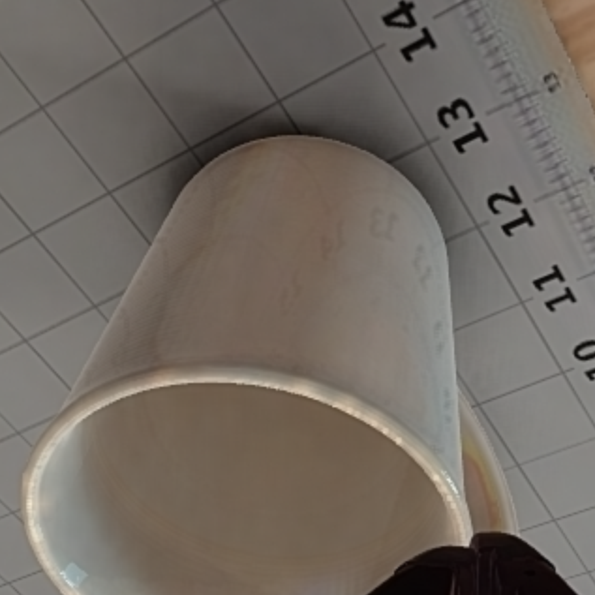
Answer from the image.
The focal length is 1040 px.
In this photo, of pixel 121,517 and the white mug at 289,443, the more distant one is the white mug at 289,443.
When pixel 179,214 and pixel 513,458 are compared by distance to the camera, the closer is pixel 179,214.
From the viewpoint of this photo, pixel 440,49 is 23.1 cm away.
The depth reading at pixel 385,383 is 17.3 cm.
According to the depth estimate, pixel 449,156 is 24.5 cm from the camera.
